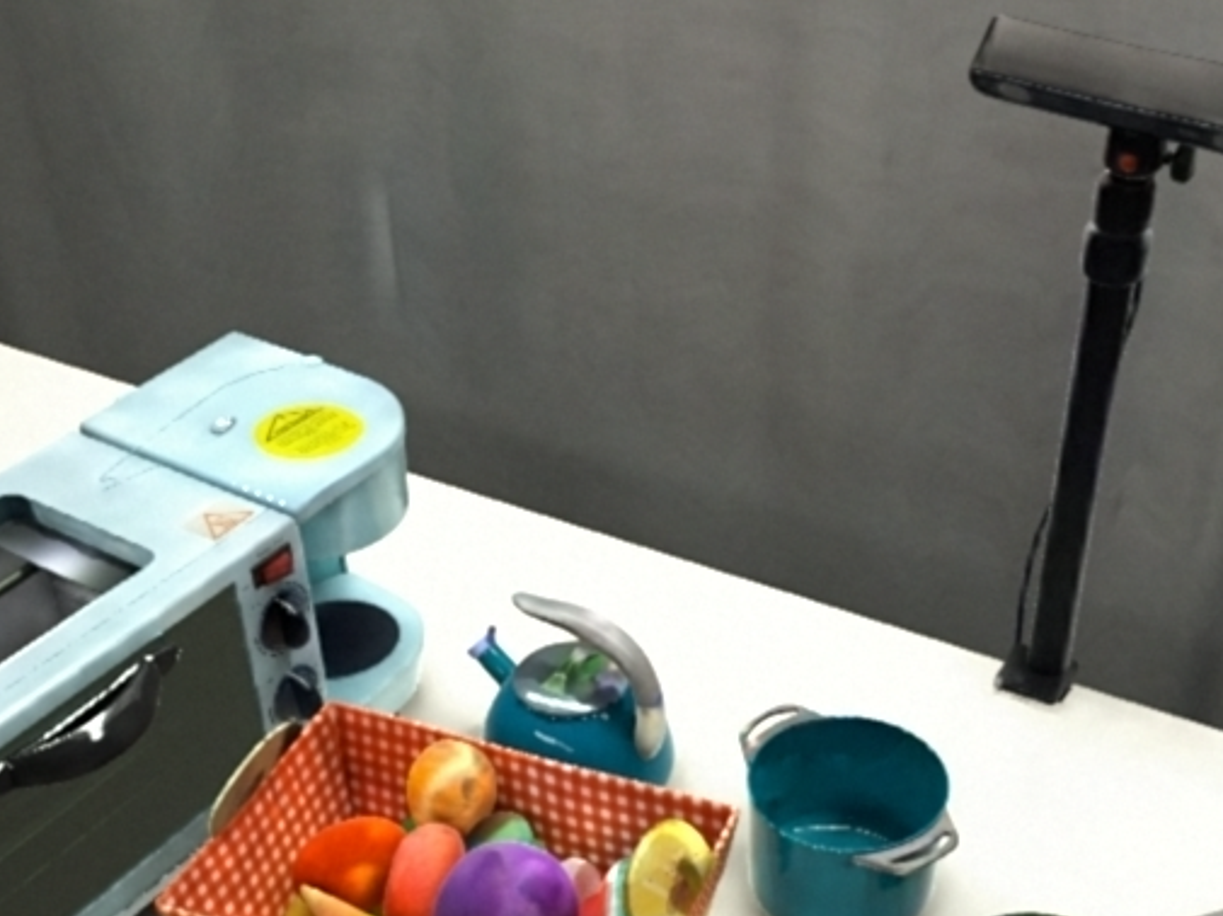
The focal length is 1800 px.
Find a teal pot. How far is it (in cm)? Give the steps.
Pixel: (822, 796)
Endpoints: (748, 829), (948, 815)
Size in pixels = sqrt((948 - 748)**2 + (829 - 815)**2) = 200 px
Actual size ~ 11.0 cm
Depth = focal length * actual size / size in pixels = 1800 * 11.0 / 200 = 99.0 cm
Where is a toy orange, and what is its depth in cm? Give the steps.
Pixel: (451, 786)
Endpoints: (409, 778), (496, 797)
Size in pixels = sqrt((496 - 409)**2 + (797 - 778)**2) = 89 px
Actual size ~ 4.9 cm
Depth = focal length * actual size / size in pixels = 1800 * 4.9 / 89 = 99.1 cm
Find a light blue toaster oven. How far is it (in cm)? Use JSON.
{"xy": [219, 558], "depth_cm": 98.5}
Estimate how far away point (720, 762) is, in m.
1.143
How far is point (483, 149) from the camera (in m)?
1.827
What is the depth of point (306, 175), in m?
1.969
